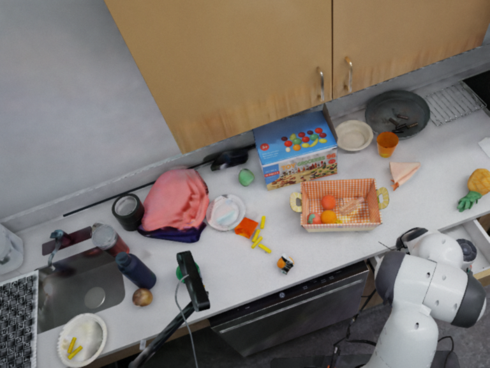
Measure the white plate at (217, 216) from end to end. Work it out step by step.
Physical size ≈ 16.0 cm
Edges: (211, 227), (240, 198)
Size in pixels = √((240 − 211)² + (227 − 198)²) = 41 px
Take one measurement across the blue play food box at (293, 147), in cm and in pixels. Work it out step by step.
Physical size ≈ 28.9 cm
Edges: (259, 157), (337, 136)
Size in pixels = √((337 − 259)² + (157 − 136)²) = 81 px
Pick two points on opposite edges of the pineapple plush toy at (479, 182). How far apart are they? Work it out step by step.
Physical size ≈ 14.9 cm
Edges: (468, 208), (486, 168)
Size in pixels = √((486 − 468)² + (208 − 168)²) = 44 px
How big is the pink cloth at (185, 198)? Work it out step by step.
Physical size ≈ 25.7 cm
Edges: (144, 200), (208, 198)
Size in pixels = √((208 − 144)² + (200 − 198)²) = 64 px
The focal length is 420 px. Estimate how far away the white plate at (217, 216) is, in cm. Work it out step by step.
Distance from the camera = focal length × physical size / size in pixels = 420 × 16.0 / 41 = 163.9 cm
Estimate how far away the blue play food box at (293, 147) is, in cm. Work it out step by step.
Distance from the camera = focal length × physical size / size in pixels = 420 × 28.9 / 81 = 149.9 cm
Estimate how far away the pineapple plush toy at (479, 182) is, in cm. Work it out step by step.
Distance from the camera = focal length × physical size / size in pixels = 420 × 14.9 / 44 = 142.2 cm
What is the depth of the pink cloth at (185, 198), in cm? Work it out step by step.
Distance from the camera = focal length × physical size / size in pixels = 420 × 25.7 / 64 = 168.7 cm
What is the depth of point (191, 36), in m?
0.885
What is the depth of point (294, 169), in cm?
155.8
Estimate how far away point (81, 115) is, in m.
1.399
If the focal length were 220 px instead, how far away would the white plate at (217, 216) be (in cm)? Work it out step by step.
Distance from the camera = focal length × physical size / size in pixels = 220 × 16.0 / 41 = 85.9 cm
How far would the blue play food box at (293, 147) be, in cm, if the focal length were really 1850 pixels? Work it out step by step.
Distance from the camera = focal length × physical size / size in pixels = 1850 × 28.9 / 81 = 660.1 cm
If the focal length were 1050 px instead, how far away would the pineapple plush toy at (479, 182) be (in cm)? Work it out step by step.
Distance from the camera = focal length × physical size / size in pixels = 1050 × 14.9 / 44 = 355.6 cm
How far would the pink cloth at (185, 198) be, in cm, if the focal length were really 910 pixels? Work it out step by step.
Distance from the camera = focal length × physical size / size in pixels = 910 × 25.7 / 64 = 365.4 cm
